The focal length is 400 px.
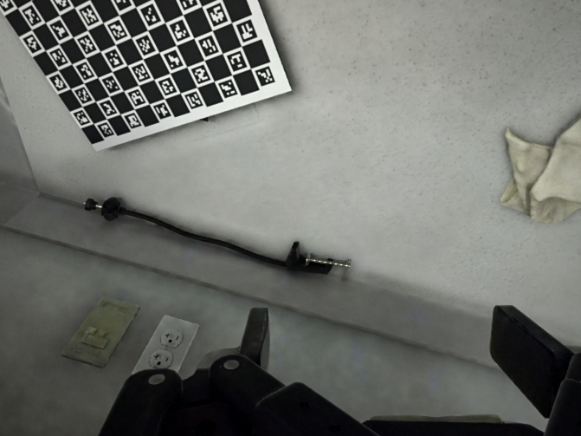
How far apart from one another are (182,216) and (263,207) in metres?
0.18

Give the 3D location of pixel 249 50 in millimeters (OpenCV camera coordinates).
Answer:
(-54, -221, 532)

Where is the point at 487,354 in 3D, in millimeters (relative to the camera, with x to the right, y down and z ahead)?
(357, 248, 721)

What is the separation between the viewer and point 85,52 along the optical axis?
0.59 metres

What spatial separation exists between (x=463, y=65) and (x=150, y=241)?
0.62 metres

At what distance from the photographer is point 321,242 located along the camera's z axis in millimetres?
755

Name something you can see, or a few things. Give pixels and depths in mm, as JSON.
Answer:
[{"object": "black flexible strip", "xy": [309, 265], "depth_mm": 771}]

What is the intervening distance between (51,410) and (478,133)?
708 millimetres

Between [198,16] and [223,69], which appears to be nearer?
[198,16]

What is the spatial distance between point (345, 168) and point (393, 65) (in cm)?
17.4

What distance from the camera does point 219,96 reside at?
58.2 centimetres

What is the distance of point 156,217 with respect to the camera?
2.670ft

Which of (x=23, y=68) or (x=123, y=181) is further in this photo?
(x=123, y=181)

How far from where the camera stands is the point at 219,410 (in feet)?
0.34

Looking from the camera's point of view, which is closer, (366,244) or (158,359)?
(158,359)

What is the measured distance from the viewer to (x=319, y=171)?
65.4 centimetres

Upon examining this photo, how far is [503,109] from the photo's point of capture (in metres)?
0.53

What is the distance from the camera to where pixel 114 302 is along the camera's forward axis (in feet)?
2.28
